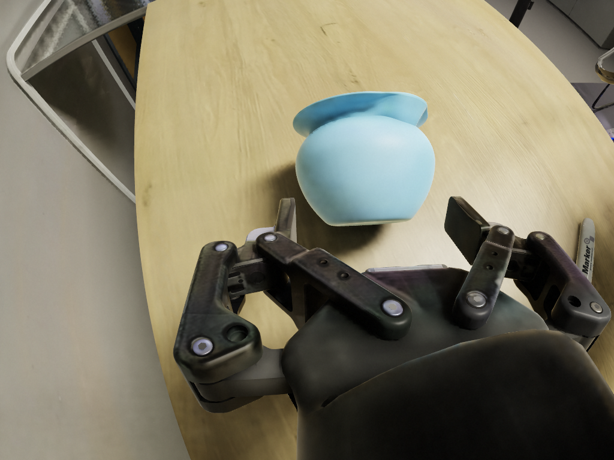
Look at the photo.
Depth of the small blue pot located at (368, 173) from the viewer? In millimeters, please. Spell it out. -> One hundred sixty-seven millimetres.
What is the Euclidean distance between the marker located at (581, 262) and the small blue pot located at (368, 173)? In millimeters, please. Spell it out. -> Two hundred fifty-two millimetres.
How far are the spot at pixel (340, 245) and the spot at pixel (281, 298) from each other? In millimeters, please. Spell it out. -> One hundred thirty-one millimetres.
